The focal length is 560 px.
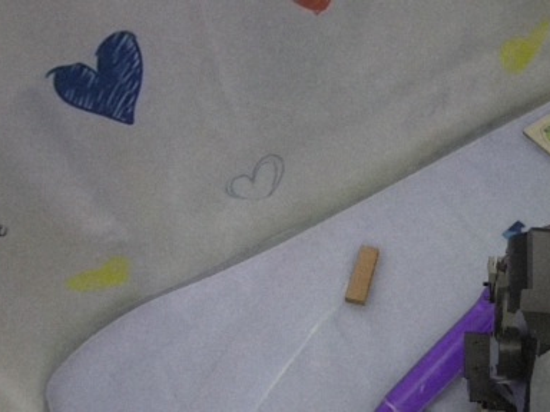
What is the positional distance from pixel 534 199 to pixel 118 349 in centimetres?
56.3

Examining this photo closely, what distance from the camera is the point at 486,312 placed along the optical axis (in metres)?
0.607

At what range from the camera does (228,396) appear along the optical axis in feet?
2.126

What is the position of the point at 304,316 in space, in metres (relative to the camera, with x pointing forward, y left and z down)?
(0.687, -0.036, 0.135)

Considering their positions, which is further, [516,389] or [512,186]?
[512,186]

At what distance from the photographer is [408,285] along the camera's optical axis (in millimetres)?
686

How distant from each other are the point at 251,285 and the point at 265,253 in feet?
0.158

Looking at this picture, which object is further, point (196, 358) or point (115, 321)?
point (115, 321)

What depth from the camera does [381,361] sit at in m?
0.641

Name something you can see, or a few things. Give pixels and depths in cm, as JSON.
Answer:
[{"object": "light wooden block", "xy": [361, 286], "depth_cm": 67.9}]

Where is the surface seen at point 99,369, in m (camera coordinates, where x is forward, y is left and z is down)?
(0.694, 0.215, 0.201)

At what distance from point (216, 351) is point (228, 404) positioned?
66 mm

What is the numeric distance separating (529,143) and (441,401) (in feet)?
1.249

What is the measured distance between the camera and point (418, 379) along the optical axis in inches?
23.04

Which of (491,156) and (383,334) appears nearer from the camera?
(383,334)

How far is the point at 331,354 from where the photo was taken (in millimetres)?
655

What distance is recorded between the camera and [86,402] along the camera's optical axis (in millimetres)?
673

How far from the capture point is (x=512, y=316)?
19.92 inches
